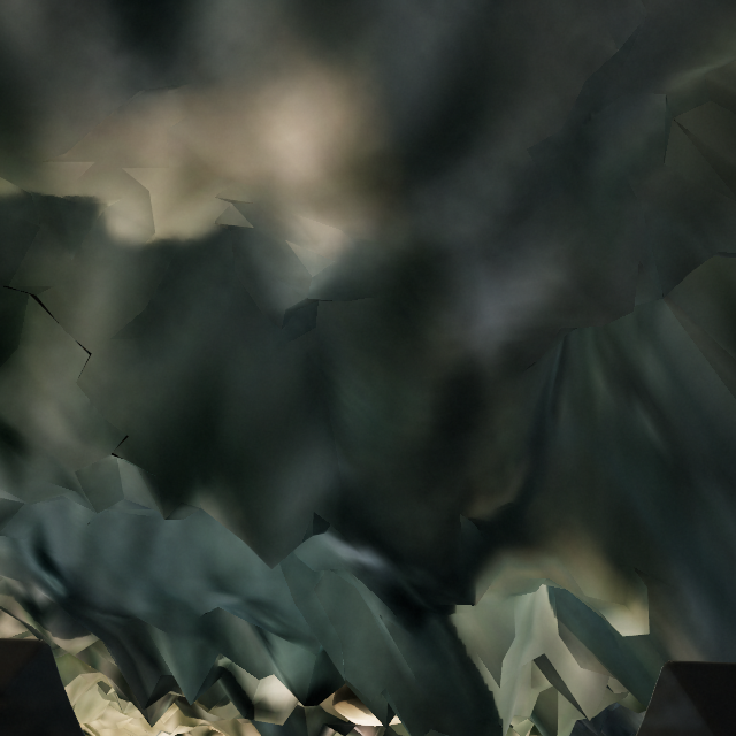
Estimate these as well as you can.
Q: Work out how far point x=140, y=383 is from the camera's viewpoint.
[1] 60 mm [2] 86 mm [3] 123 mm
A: [2] 86 mm
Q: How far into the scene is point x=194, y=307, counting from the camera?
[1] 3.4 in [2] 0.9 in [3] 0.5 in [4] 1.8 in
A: [1] 3.4 in
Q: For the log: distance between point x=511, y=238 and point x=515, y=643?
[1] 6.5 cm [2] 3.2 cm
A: [1] 6.5 cm
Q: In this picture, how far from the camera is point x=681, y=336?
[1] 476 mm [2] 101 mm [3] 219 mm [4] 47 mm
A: [2] 101 mm
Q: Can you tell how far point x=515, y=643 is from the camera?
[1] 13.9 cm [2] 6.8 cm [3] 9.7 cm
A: [3] 9.7 cm
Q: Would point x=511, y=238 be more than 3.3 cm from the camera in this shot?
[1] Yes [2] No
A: [1] Yes
